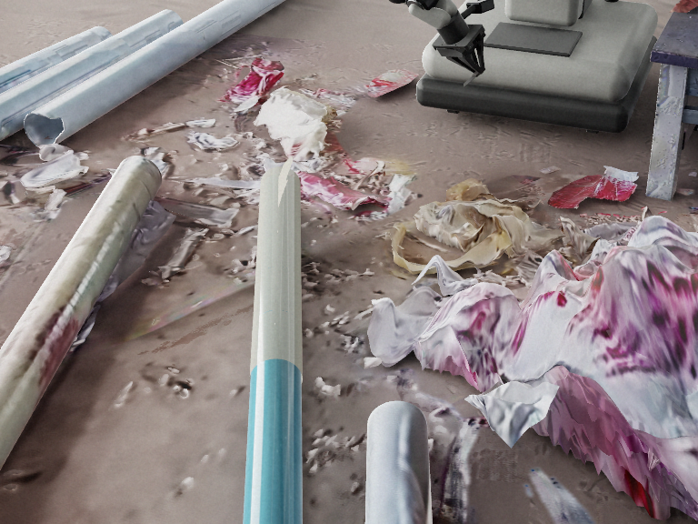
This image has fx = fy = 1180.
Query: Please compare the stained beige pipe located at (62, 294) and the spot at (453, 87) and say which is nearer to the camera.
Result: The stained beige pipe located at (62, 294) is the nearer one.
Query: How far off is the red scrap located at (613, 187) from whoever took this picture? Give it in centimetres.
Result: About 245 centimeters.
Query: how far the red scrap located at (613, 187) from the stained beige pipe located at (62, 294)
Give it in centimetres.
Result: Around 115 centimeters.
